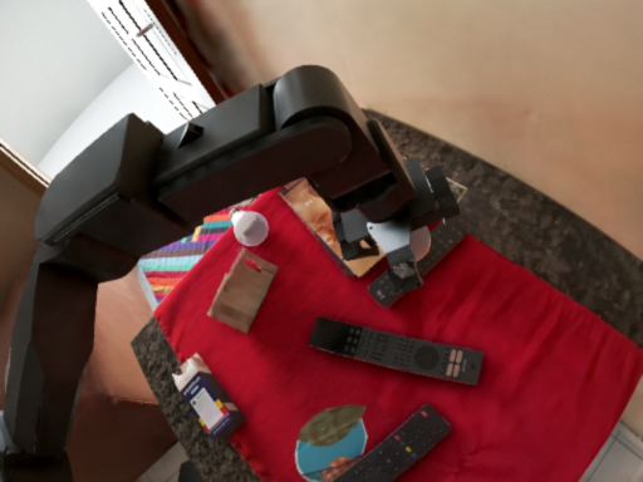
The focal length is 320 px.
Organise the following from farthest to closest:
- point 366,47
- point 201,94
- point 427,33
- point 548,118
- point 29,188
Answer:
point 29,188 → point 201,94 → point 366,47 → point 427,33 → point 548,118

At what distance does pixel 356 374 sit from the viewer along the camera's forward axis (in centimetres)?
40.1

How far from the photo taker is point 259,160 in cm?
20.8

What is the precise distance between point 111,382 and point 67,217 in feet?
2.926

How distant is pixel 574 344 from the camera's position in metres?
0.318

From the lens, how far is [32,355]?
219 mm

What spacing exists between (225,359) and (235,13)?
0.757 metres

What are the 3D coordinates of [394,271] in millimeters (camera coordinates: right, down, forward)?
(65, 27, 279)

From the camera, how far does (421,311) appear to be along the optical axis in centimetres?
41.4

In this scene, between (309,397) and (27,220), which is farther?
(27,220)

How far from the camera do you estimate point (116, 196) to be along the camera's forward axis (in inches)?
7.81

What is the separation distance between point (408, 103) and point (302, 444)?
22.39 inches

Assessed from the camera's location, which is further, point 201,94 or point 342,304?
point 201,94

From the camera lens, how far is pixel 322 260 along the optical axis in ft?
1.635

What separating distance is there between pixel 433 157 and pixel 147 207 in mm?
466

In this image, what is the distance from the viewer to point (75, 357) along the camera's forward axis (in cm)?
26.8

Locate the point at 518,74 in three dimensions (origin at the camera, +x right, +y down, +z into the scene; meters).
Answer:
(0.243, -0.206, 0.311)
